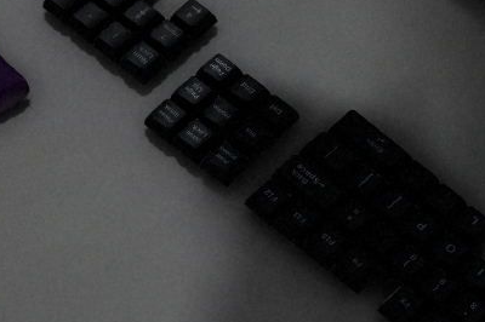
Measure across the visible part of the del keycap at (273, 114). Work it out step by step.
Physical size ~ 1.8 cm
Edge pixels: (263, 104), (288, 129)
Size in pixels = sqrt((288 - 263)**2 + (129 - 104)**2) = 35 px
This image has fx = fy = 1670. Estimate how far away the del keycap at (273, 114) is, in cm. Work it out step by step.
Depth = focal length * physical size / size in pixels = 1670 * 1.8 / 35 = 85.9 cm
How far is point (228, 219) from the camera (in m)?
0.80
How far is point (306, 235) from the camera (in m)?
0.79
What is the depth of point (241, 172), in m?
0.81
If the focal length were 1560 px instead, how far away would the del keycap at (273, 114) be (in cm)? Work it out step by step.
Depth = focal length * physical size / size in pixels = 1560 * 1.8 / 35 = 80.2 cm
